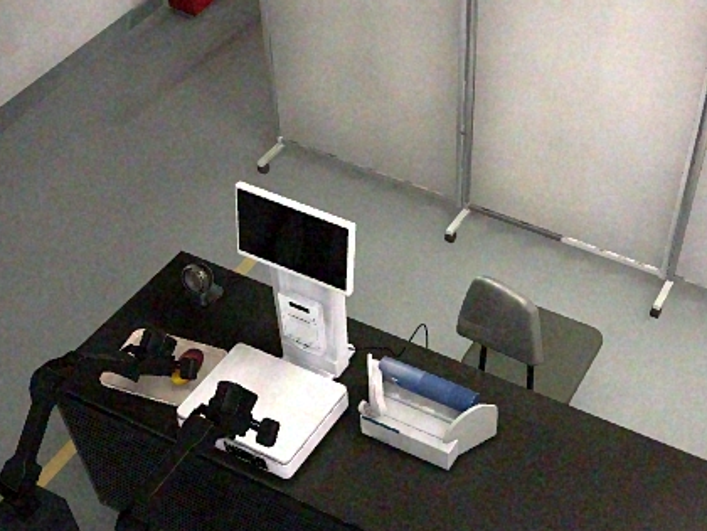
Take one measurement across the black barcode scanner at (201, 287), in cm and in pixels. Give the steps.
Actual size ≈ 13.5 cm
Endpoints: (185, 268), (213, 301)
Size in pixels = sqrt((213 - 185)^2 + (301 - 268)^2) = 43 px
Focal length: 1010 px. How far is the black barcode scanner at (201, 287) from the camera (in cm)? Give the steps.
Depth = focal length * actual size / size in pixels = 1010 * 13.5 / 43 = 317.1 cm
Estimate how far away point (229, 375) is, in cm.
284.5
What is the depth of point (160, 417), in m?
2.852
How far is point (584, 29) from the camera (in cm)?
377.3
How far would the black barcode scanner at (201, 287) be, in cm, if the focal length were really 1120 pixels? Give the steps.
Depth = focal length * actual size / size in pixels = 1120 * 13.5 / 43 = 351.6 cm
